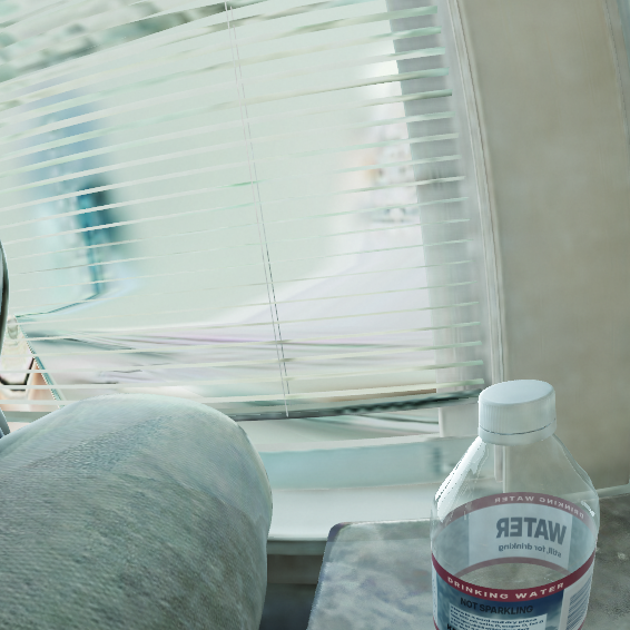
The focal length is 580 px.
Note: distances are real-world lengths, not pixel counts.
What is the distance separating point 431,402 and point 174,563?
34.1cm

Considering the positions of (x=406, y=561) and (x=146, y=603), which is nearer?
(x=146, y=603)

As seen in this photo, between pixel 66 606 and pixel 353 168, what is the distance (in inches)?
16.47

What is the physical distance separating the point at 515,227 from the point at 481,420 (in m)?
0.31

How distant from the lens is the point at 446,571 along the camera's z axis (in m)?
0.19

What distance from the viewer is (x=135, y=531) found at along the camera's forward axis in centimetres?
24.4

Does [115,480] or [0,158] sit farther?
[0,158]

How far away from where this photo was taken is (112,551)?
224mm

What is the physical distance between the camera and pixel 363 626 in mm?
334

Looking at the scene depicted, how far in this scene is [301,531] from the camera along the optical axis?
1.765 feet

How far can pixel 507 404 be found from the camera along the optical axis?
0.18 m

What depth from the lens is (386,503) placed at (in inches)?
22.30

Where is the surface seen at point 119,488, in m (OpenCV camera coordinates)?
(-0.096, 0.088, 0.271)

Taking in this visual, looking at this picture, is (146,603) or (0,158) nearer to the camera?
(146,603)

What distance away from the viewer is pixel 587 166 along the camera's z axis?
43.6 cm

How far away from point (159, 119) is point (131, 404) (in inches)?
11.14

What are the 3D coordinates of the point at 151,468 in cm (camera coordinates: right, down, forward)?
(-8.9, 8.6, 30.4)
